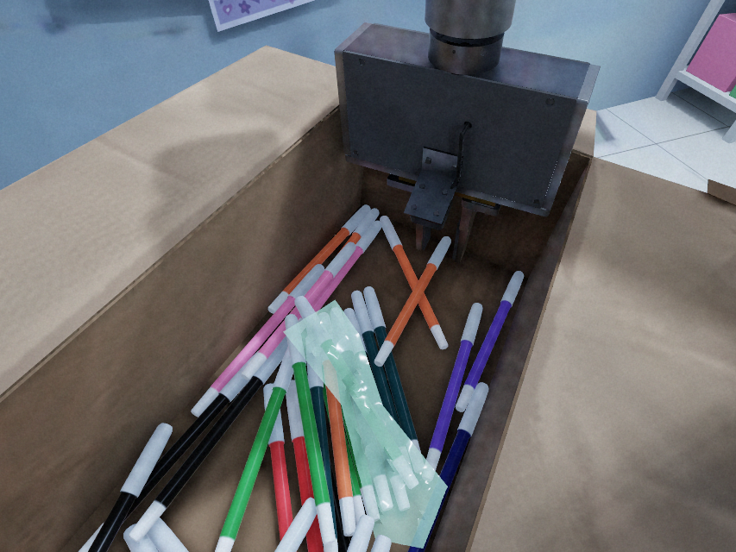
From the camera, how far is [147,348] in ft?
0.799

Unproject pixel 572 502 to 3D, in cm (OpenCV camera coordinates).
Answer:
(7.3, 8.1, 16.2)

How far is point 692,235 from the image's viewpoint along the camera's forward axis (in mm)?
256

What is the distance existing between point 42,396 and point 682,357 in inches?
10.76

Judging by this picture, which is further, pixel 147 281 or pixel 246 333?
pixel 246 333

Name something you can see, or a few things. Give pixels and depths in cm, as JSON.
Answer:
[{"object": "green marker", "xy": [298, 373], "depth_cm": 29.9}, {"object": "translucent green wrapper", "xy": [414, 490], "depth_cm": 26.2}, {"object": "orange marker", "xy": [397, 327], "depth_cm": 33.8}]

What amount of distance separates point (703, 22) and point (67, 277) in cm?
209.5

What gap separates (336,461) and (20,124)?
898 mm

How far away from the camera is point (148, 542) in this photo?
245mm

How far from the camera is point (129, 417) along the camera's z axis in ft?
0.833

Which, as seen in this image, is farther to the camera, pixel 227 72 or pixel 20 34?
pixel 20 34

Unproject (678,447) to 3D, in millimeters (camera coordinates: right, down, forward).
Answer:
(119, 66, 173)

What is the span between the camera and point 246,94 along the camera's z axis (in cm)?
32.6

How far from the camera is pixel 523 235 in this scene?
1.241ft

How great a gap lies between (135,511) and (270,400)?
9.1 cm

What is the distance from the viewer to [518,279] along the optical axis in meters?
0.389

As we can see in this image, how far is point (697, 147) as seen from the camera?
5.145 ft

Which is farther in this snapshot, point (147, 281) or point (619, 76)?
point (619, 76)
